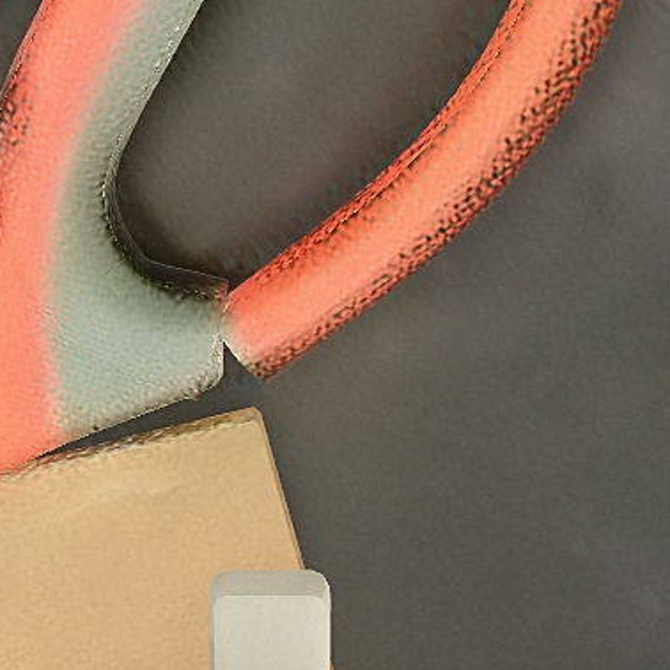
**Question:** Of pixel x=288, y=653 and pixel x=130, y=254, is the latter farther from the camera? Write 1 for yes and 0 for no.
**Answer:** 1

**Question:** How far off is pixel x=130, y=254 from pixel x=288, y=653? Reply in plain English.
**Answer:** Going straight from pixel x=288, y=653 to pixel x=130, y=254 covers 5.8 cm.

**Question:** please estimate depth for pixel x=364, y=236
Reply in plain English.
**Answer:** Along the camera's viewing axis, pixel x=364, y=236 is 13.8 cm out.

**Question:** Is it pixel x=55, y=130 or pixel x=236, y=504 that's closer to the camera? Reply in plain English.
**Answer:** Checking pixel x=55, y=130 against pixel x=236, y=504, the one with less depth is pixel x=55, y=130.

